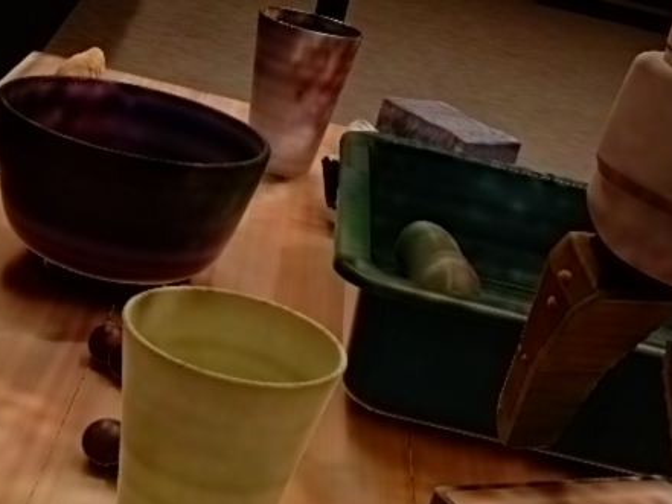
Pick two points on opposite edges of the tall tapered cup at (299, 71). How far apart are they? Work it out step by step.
Actual span ≈ 12.0 cm
Edge pixels: (274, 173), (314, 13)
Apparent span = √((314 - 274)² + (173 - 13)²) = 165 px
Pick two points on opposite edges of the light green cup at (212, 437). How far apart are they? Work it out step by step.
Actual span ≈ 6.4 cm
Edge pixels: (120, 434), (309, 441)
Apparent span = √((309 - 120)² + (441 - 434)²) = 189 px
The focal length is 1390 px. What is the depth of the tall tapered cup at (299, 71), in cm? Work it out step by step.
Distance from the camera = focal length × actual span / apparent span = 1390 × 12.0 / 165 = 101.1 cm
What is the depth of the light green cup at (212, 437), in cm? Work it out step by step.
Distance from the camera = focal length × actual span / apparent span = 1390 × 6.4 / 189 = 47.1 cm
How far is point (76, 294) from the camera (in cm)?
69.6
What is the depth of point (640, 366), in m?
0.617
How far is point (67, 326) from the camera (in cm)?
65.8
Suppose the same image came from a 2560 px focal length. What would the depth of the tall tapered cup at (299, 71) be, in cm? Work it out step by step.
Distance from the camera = focal length × actual span / apparent span = 2560 × 12.0 / 165 = 186.2 cm
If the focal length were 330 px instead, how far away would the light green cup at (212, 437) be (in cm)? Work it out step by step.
Distance from the camera = focal length × actual span / apparent span = 330 × 6.4 / 189 = 11.2 cm
